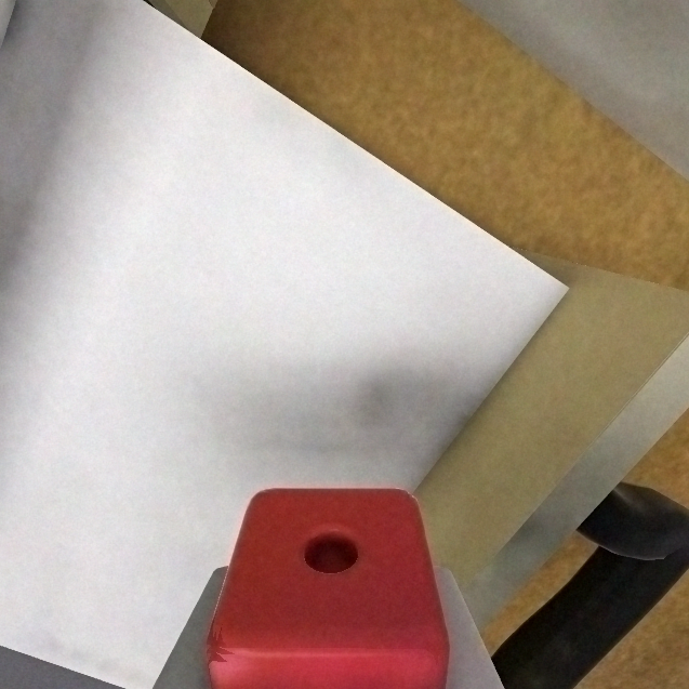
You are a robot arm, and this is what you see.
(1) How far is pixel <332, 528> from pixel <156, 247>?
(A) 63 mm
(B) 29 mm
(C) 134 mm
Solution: (C)
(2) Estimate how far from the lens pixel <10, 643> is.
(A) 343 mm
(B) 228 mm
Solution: (B)
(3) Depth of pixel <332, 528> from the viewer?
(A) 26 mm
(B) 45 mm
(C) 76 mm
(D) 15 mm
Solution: (C)
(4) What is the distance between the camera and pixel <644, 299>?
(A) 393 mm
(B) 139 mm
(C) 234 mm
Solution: (B)
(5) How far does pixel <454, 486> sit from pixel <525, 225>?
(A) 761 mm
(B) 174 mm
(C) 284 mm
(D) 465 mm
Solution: (B)
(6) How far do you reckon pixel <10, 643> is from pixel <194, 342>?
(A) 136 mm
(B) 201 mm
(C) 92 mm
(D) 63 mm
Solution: (B)
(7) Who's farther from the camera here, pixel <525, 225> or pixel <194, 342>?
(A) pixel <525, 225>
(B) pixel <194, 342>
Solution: (A)
